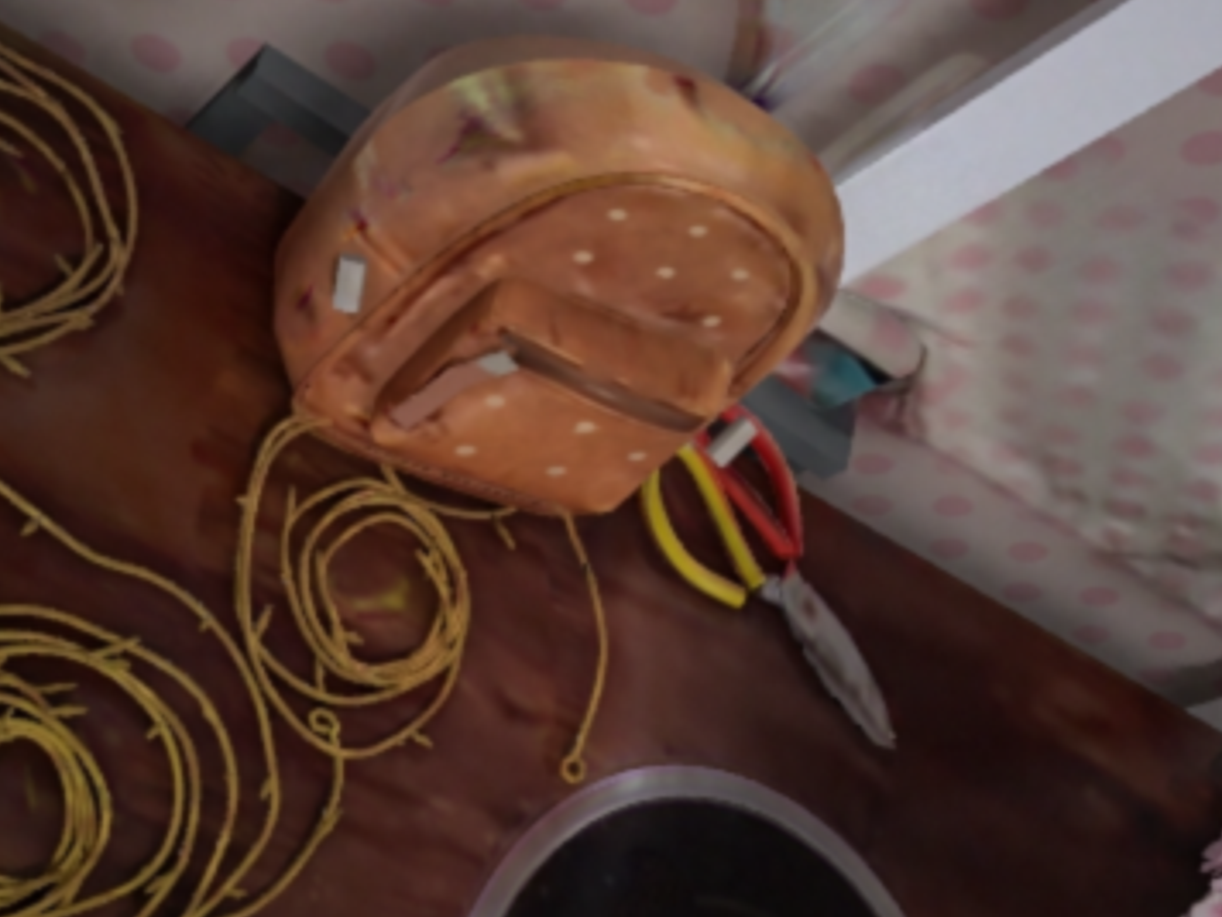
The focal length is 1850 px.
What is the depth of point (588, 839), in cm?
80.8
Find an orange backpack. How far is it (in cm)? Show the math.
Location: (602, 248)
Opposite edges: (349, 141), (730, 407)
Size in the image = √((730 − 349)² + (407 − 141)²) = 465 px
Physical size ≈ 19.1 cm
Distance = focal length × physical size / size in the image = 1850 × 19.1 / 465 = 76.0 cm
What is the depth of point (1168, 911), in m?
1.041
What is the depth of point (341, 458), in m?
0.801
